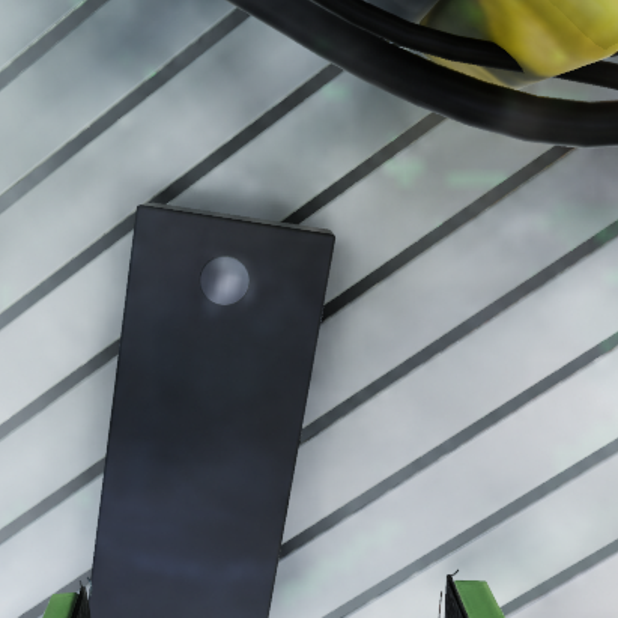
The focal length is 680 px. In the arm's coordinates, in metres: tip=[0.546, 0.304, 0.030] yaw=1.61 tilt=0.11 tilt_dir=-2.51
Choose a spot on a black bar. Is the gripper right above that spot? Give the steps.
Black bar: pixel (244, 349)
Spot straight below the gripper: (276, 499)
Error right in the image ≈ -0.007 m
Error up in the image ≈ 0.047 m
Image right, in the arm's axes = (cos(yaw), sin(yaw)) = (cos(1.61), sin(1.61)) = (-0.039, 0.999)
Image up, in the arm's axes = (-sin(yaw), cos(yaw)) = (-0.999, -0.039)
Move = error right × image right + error up × image up = -0.007 × (-0.039, 0.999) + 0.047 × (-0.999, -0.039) = (-0.047, -0.009) m
New position = tip + move = (0.546, 0.304) + (-0.047, -0.009) = (0.499, 0.295) m
Length of the move = √((-0.047)² + (-0.009)²) = 0.048 m
Lined up (within 0.02 m)? 0.048 ≥ 0.02, so no
